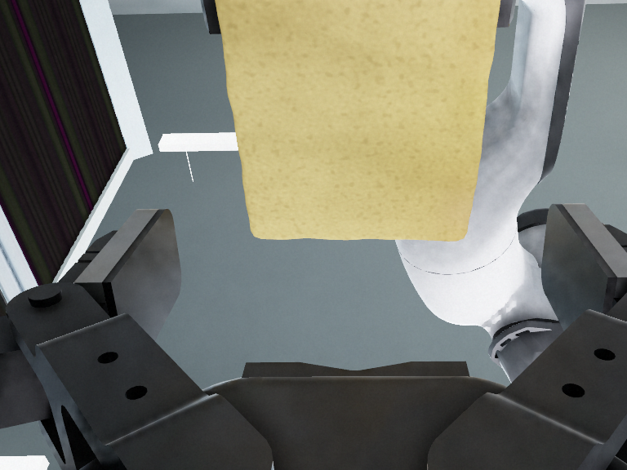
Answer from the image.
Which is closer to the camera if you compare the spot at pixel (126, 352) and the spot at pixel (21, 212)?
a. the spot at pixel (126, 352) b. the spot at pixel (21, 212)
Answer: a. the spot at pixel (126, 352)
Depth estimate for the spot at pixel (192, 383), please.
a. 5.3 cm b. 7.5 cm
Answer: b. 7.5 cm
Depth estimate for the spot at pixel (59, 89), please.
a. 187.6 cm b. 127.6 cm
Answer: b. 127.6 cm
Tell me how far into the scene the spot at pixel (497, 145) sits, measured from the camera.
a. 71.6 cm b. 47.1 cm
Answer: b. 47.1 cm
What depth does the camera see the spot at pixel (411, 467) at?
a. 6.9 cm b. 10.6 cm
Answer: a. 6.9 cm
The spot at pixel (497, 145) is how far from the spot at pixel (21, 212)?
a. 157.4 cm b. 92.8 cm
Answer: b. 92.8 cm
